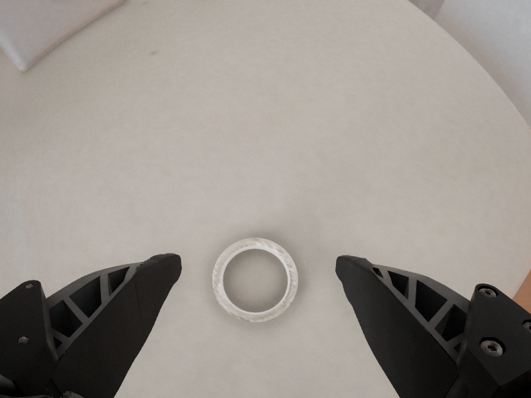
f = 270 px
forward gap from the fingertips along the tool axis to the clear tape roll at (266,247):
2.9 centimetres.
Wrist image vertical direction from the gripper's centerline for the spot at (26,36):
Up.
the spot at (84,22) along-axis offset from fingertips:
17.3 centimetres.
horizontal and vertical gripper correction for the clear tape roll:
0.7 centimetres to the right, 0.1 centimetres up.
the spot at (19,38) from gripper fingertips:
35.5 centimetres.
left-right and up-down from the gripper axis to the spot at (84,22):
21.3 centimetres to the left, 21.8 centimetres up.
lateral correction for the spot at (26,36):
Left.
